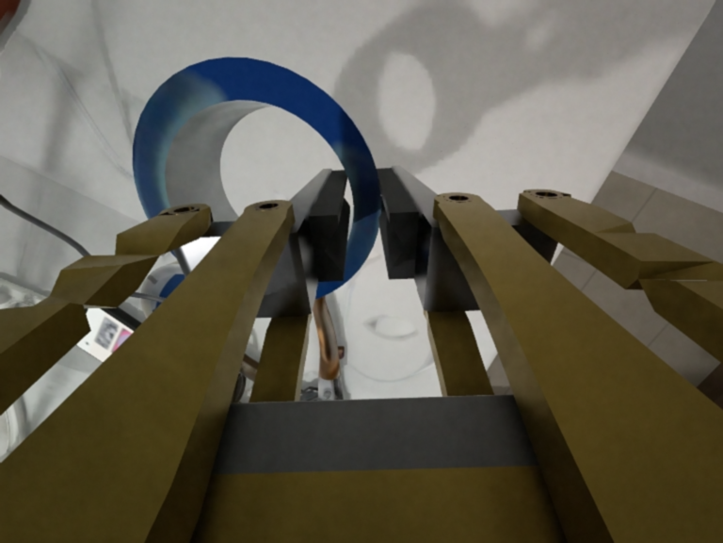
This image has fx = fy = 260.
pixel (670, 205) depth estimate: 35.9 in
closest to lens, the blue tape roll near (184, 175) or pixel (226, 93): Pixel (226, 93)
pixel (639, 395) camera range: 0.6 in
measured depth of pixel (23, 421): 15.4 in
